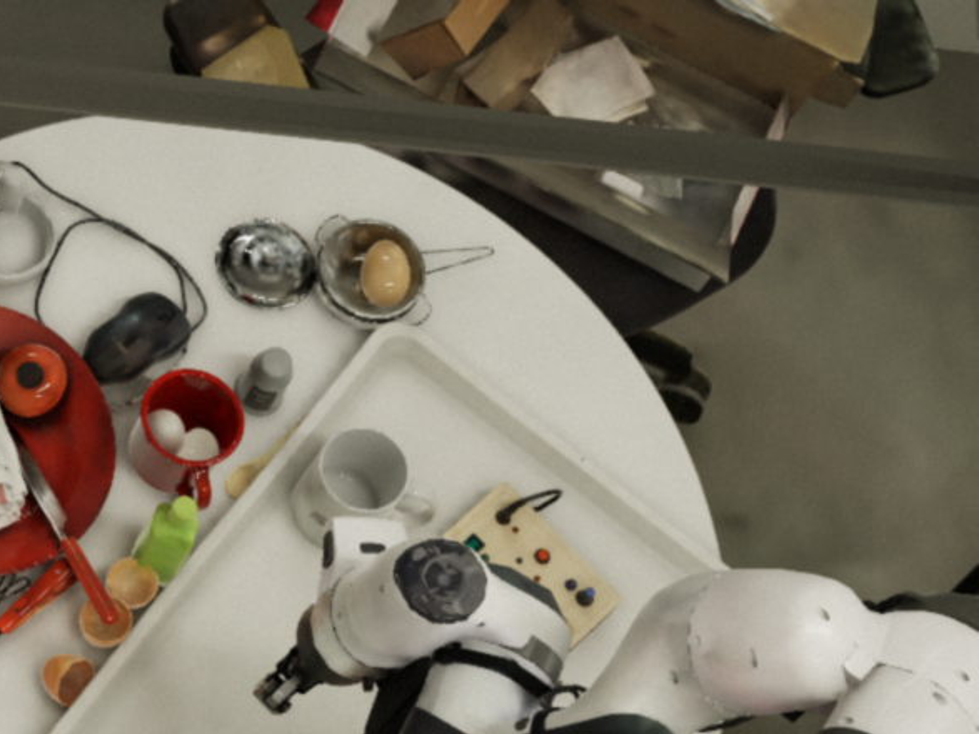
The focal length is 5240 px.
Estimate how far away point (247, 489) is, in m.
4.55
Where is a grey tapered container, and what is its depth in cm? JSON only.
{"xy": [269, 381], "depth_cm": 456.2}
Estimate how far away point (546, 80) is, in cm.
497.3
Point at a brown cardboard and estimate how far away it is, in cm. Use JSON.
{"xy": [476, 89], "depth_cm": 493.3}
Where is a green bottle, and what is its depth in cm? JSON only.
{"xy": [167, 542], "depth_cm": 446.0}
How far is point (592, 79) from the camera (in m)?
4.98
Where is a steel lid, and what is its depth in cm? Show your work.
Position in the image: (269, 247)
Endpoints: (215, 264), (314, 264)
Span in pixels = 314 - 215 = 99 px
True span ≈ 9.2 cm
Depth = focal length · true span / span in pixels = 5240 · 9.2 / 99 = 486.9 cm
